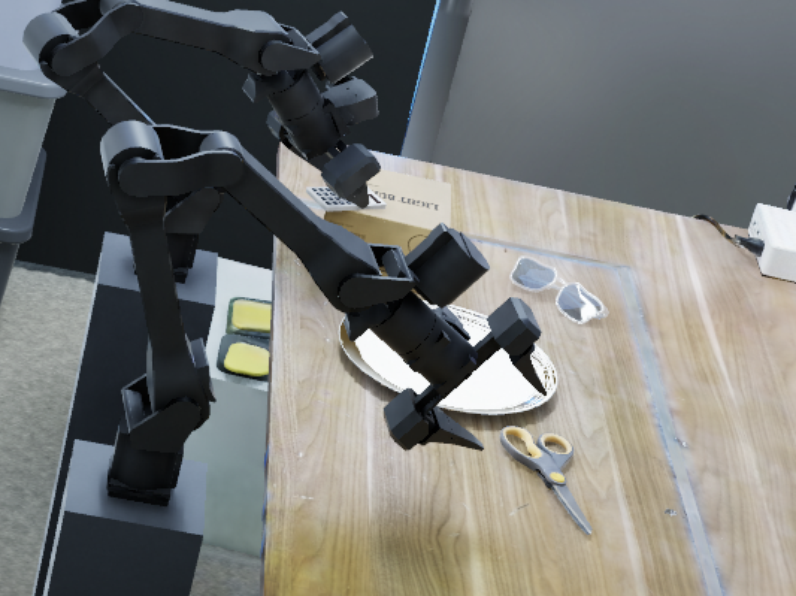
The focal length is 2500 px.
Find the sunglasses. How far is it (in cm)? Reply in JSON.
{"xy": [530, 268], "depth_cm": 315.2}
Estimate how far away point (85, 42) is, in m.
2.746
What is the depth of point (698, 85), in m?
4.674
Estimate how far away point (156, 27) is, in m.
2.797
